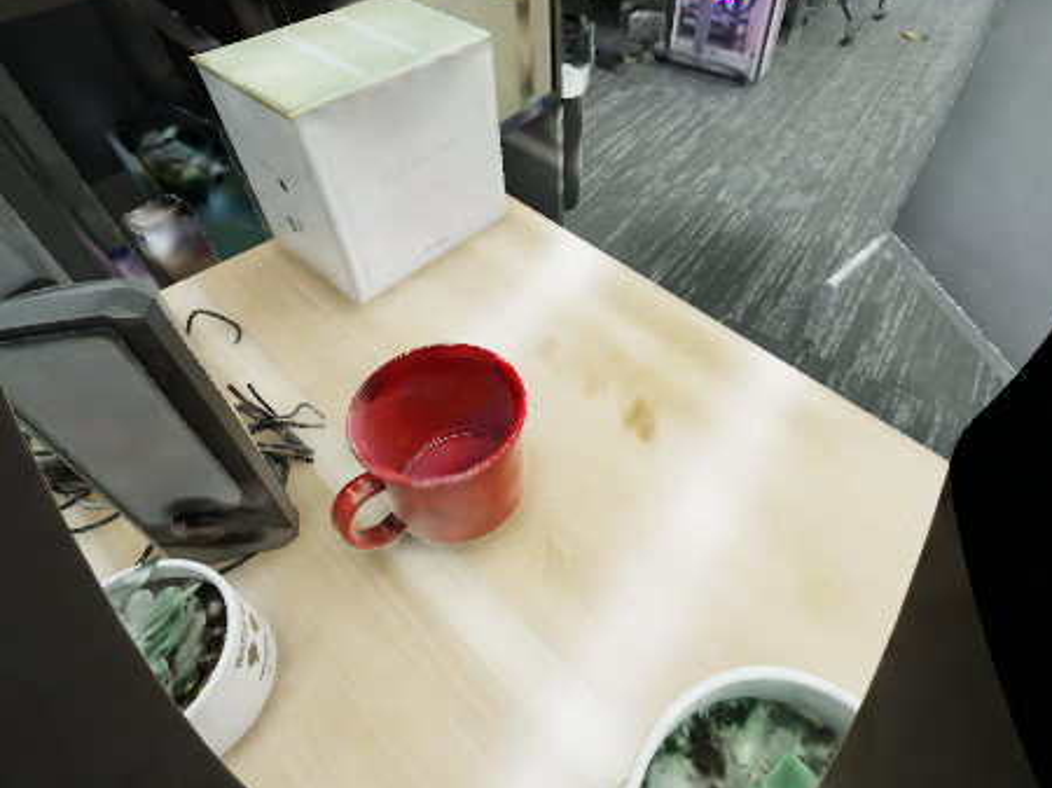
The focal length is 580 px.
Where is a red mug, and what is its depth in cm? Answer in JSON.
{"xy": [445, 489], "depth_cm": 27.8}
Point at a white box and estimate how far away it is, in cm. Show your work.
Position in the image: (407, 111)
Edge pixels: (255, 190), (495, 77)
Size in the image = √((495 - 255)² + (190 - 77)²) = 265 px
True size ≈ 19.8 cm
Distance = focal length · true size / size in the image = 580 · 19.8 / 265 = 43.3 cm
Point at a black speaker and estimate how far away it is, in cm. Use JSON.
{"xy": [94, 372], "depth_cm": 21.7}
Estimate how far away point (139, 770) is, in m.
0.019
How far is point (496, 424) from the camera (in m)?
0.362
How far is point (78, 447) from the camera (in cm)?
23.9
